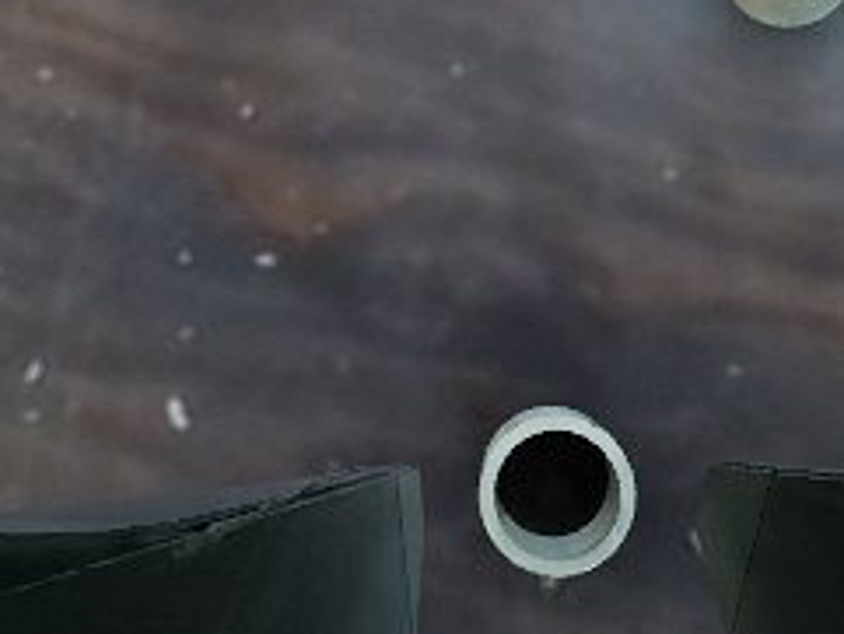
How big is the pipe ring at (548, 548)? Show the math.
Physical size: about 2.2 cm
Edge pixels: (556, 406), (556, 577)
Size in pixels = 577 - 406 = 171 px
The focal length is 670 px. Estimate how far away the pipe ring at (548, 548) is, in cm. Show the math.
Distance = focal length * physical size / size in pixels = 670 * 2.2 / 171 = 8.6 cm
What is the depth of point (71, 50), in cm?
10.9
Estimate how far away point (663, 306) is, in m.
0.104
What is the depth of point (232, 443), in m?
0.102
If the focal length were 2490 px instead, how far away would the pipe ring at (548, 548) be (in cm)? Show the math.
Distance = focal length * physical size / size in pixels = 2490 * 2.2 / 171 = 32.0 cm
